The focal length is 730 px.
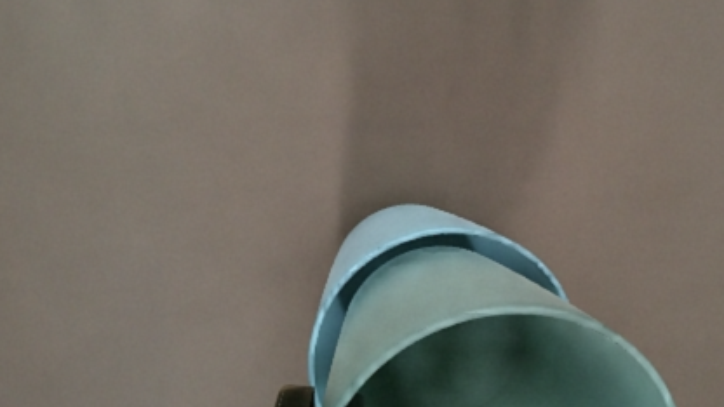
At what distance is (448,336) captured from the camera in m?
0.223

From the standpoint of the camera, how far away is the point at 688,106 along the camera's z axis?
0.924 ft

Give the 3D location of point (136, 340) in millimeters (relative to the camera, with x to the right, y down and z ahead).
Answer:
(-84, 51, 283)

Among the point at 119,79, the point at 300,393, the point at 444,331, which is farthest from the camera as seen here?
the point at 119,79

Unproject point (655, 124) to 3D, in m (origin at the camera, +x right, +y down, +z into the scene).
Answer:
(0.116, -0.031, 0.282)

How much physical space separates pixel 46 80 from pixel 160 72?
0.038 metres

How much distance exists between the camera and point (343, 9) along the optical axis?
265 millimetres

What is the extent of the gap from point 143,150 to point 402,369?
0.123 meters

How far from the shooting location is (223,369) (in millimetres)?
288

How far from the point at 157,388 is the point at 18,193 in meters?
0.088

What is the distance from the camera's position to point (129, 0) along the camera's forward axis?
0.851 ft

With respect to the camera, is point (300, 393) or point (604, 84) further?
point (604, 84)

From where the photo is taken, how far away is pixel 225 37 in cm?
26.4

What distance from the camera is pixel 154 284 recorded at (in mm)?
280

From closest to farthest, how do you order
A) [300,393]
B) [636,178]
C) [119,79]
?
[300,393] < [119,79] < [636,178]

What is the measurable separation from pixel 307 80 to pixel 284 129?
0.020 m

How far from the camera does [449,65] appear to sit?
272 millimetres

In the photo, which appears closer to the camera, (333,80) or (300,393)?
(300,393)

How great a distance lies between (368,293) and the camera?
0.192 m

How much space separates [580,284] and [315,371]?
0.445ft

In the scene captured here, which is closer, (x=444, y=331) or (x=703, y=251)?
(x=444, y=331)

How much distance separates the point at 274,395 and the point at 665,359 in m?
0.164

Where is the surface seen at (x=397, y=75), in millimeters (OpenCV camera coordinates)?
(13, -47, 271)
